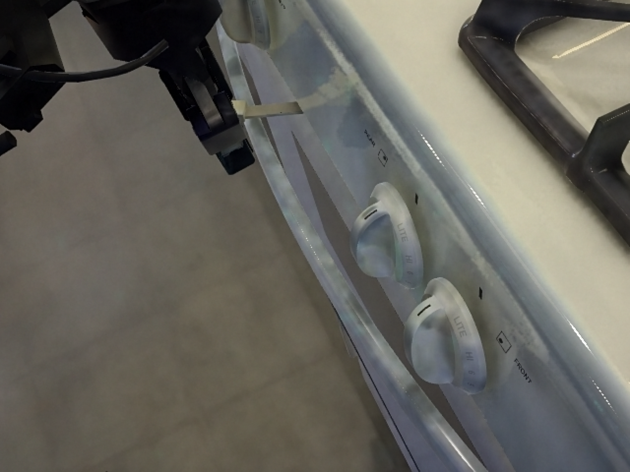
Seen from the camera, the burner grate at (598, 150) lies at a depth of 0.47 m.
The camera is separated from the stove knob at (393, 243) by 0.56 m.
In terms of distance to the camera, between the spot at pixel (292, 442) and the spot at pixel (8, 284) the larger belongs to the spot at pixel (8, 284).
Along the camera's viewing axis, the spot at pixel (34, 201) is 2.00 m out.
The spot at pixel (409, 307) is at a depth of 0.69 m.
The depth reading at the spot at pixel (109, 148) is 2.05 m.
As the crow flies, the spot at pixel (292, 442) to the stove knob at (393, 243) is 1.00 m.
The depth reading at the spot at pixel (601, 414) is 0.41 m.
